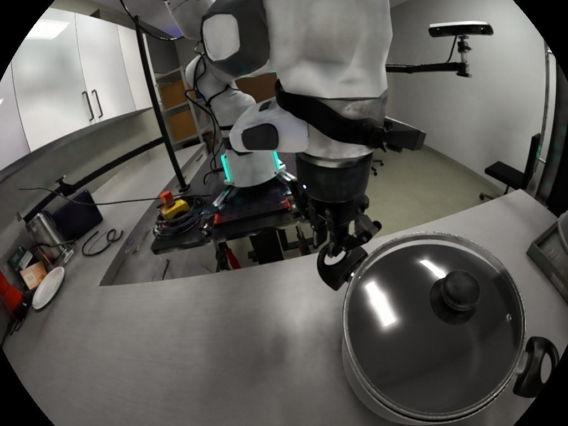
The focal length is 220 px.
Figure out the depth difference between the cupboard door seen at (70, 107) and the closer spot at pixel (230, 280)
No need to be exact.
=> 15 cm
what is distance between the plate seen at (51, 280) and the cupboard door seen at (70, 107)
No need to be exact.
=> 80 cm
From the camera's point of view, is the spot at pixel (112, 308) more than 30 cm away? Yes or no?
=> Yes
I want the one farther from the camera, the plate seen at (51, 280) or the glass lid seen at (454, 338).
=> The plate
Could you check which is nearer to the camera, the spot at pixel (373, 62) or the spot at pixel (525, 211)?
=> The spot at pixel (373, 62)
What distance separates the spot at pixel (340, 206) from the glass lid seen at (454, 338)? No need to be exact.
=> 18 cm
